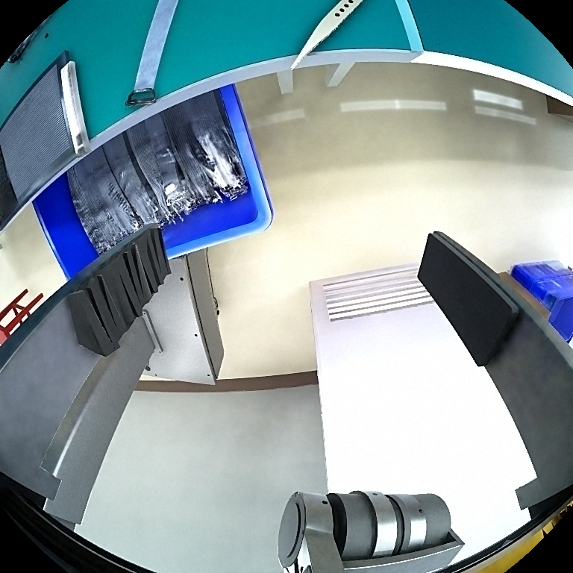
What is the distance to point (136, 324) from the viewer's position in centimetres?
64.7

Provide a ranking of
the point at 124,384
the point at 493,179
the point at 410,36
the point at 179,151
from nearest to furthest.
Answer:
the point at 410,36 < the point at 179,151 < the point at 124,384 < the point at 493,179

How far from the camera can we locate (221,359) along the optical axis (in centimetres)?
94.6

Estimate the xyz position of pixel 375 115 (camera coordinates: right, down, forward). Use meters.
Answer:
(0.324, -0.623, 0.713)

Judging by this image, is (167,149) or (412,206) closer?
(167,149)

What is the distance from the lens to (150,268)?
73 millimetres

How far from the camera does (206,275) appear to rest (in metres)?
0.771

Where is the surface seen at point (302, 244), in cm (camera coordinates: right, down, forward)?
(6.5, -17.2, 100.1)

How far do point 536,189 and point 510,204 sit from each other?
238 millimetres

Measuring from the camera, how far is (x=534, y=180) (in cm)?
73.1

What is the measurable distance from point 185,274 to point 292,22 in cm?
60.1

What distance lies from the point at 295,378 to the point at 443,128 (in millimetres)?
1473

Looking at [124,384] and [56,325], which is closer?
[56,325]

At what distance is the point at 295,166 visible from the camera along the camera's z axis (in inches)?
32.86

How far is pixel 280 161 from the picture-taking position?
0.827 m

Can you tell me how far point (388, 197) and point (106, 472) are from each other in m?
2.119

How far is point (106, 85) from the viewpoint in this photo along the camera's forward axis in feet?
0.350
